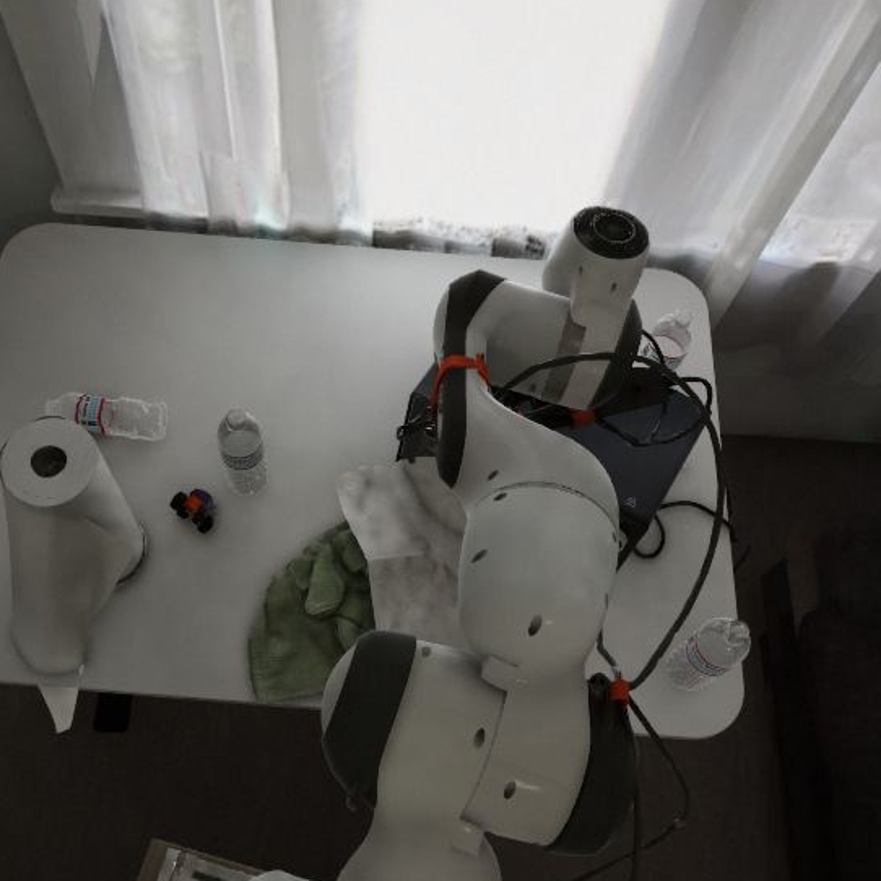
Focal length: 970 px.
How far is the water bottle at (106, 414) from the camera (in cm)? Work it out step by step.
True span: about 18.7 cm
Edges: (45, 405), (167, 423)
Apparent span = sqrt((167 - 45)^2 + (423 - 405)^2) = 123 px
Depth = focal length * true span / apparent span = 970 * 18.7 / 123 = 147.5 cm
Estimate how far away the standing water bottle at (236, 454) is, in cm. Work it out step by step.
True span: about 6.2 cm
Edges: (221, 458), (264, 449)
Apparent span = sqrt((264 - 221)^2 + (458 - 449)^2) = 44 px
Depth = focal length * true span / apparent span = 970 * 6.2 / 44 = 136.7 cm
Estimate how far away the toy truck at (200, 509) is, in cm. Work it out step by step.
True span: about 7.1 cm
Edges: (177, 492), (214, 520)
Apparent span = sqrt((214 - 177)^2 + (520 - 492)^2) = 46 px
Depth = focal length * true span / apparent span = 970 * 7.1 / 46 = 149.7 cm
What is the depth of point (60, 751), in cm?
201.9
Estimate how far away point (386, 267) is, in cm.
164.9
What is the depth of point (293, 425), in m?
1.515
